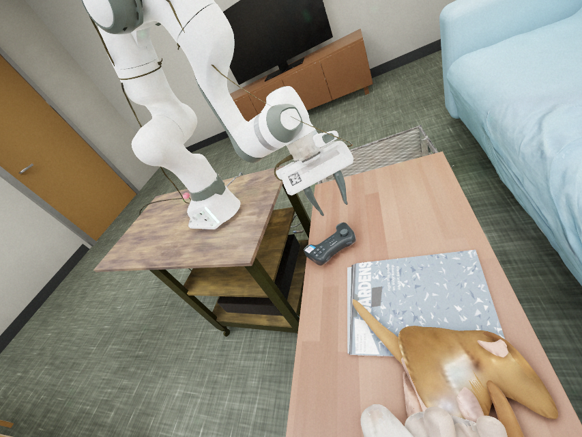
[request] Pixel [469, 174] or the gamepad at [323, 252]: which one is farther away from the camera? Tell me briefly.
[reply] Looks like pixel [469, 174].
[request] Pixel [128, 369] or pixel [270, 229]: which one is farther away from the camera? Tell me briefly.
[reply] Looks like pixel [128, 369].
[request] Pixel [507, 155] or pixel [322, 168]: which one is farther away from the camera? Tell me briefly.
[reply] Looks like pixel [507, 155].
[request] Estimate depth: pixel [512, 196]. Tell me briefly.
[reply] 4.2 feet, roughly.
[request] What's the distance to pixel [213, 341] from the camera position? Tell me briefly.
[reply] 4.3 feet.
